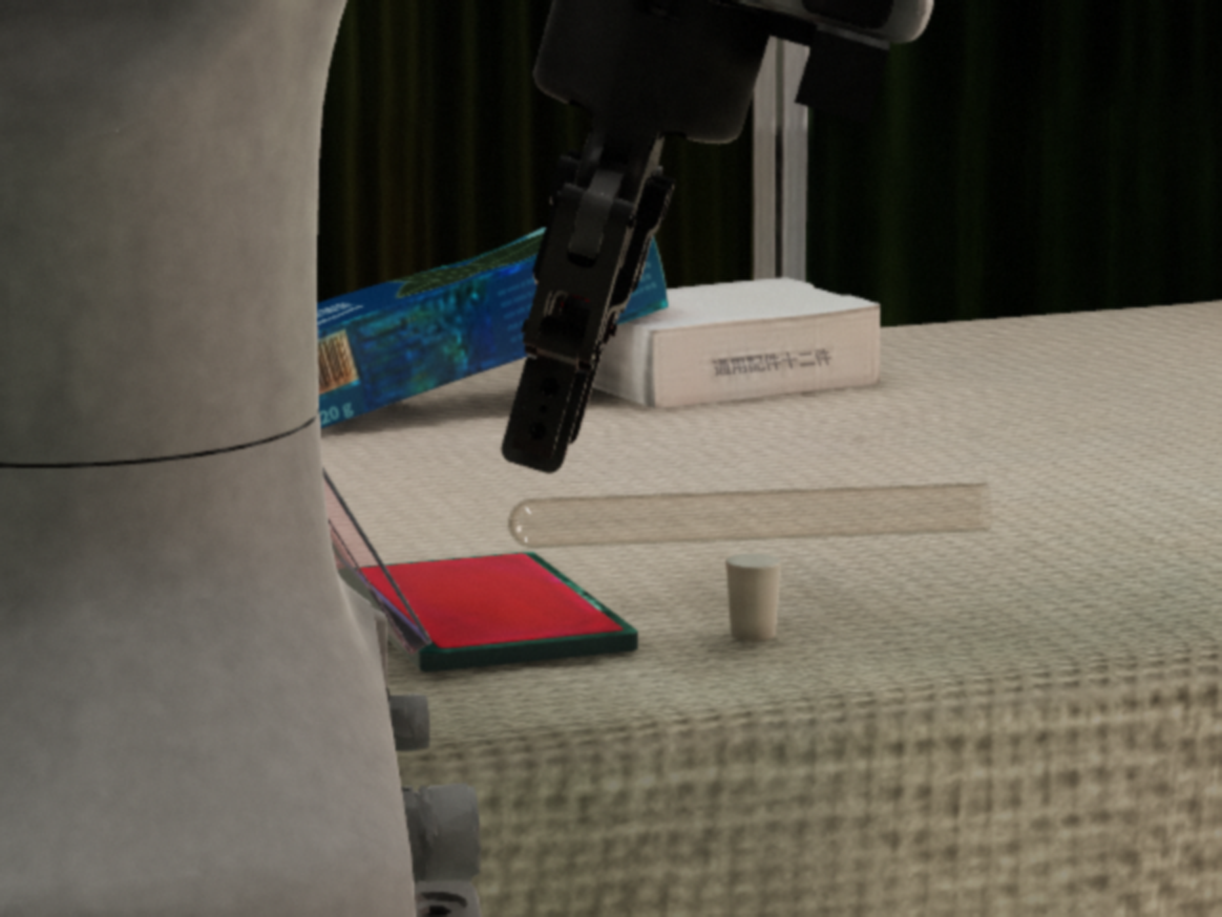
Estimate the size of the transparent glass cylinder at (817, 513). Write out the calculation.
Real span ≈ 19.4 cm
Endpoints: (508, 524), (992, 507)
Span in pixels = √((992 - 508)² + (524 - 507)²) = 484 px
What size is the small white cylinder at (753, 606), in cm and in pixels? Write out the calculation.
Real span ≈ 3.1 cm
Endpoints: (753, 554), (753, 641)
Span in pixels = 641 - 554 = 87 px
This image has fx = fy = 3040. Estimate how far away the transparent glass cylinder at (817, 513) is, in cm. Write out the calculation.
Depth = focal length · real span / span in pixels = 3040 · 19.4 / 484 = 121.9 cm
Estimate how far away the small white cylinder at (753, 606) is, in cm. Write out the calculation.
Depth = focal length · real span / span in pixels = 3040 · 3.1 / 87 = 108.3 cm
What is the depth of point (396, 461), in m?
1.361
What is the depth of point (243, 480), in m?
0.699
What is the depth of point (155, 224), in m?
0.675
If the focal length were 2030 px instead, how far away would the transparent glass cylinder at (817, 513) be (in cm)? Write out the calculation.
Depth = focal length · real span / span in pixels = 2030 · 19.4 / 484 = 81.4 cm
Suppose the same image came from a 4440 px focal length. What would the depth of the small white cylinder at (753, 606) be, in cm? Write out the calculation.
Depth = focal length · real span / span in pixels = 4440 · 3.1 / 87 = 158.2 cm
